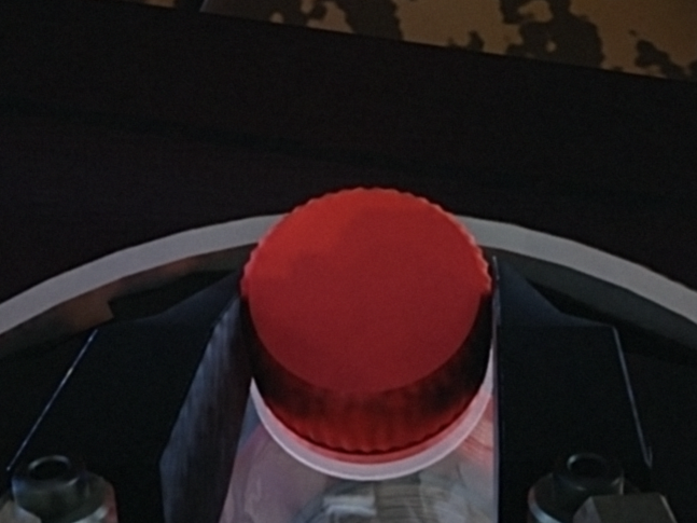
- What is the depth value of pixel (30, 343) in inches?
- 8.4 inches
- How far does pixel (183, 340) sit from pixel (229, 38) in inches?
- 18.3 inches
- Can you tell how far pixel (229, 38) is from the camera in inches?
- 22.2 inches
